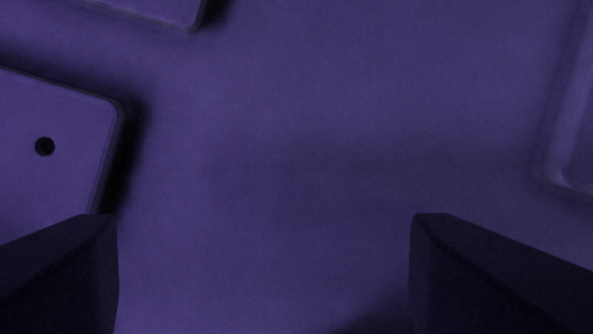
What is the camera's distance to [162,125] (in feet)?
0.596

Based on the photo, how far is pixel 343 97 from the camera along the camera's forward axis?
0.182 metres

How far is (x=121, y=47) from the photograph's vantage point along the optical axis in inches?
7.12

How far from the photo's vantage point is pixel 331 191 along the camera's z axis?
183 mm

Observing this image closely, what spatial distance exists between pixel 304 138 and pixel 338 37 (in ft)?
0.061

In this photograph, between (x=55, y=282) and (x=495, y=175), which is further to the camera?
(x=495, y=175)

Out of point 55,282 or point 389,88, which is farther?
point 389,88

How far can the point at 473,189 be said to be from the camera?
18.3cm

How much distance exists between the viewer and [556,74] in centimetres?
18.3

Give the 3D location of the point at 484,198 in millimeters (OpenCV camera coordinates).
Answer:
(33, 6, 183)

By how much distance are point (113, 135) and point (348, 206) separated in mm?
43

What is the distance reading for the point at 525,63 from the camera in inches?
7.18

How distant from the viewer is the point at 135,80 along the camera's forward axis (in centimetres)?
18.1

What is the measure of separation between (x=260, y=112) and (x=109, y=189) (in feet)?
0.098

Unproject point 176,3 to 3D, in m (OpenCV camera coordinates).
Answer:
(-0.020, -0.027, 0.172)

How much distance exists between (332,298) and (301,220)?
0.049ft

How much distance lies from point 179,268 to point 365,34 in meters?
0.053

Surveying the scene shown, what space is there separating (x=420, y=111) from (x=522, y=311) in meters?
0.105

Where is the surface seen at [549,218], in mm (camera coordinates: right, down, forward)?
(44, 9, 184)

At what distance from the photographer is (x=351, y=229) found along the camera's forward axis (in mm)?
183
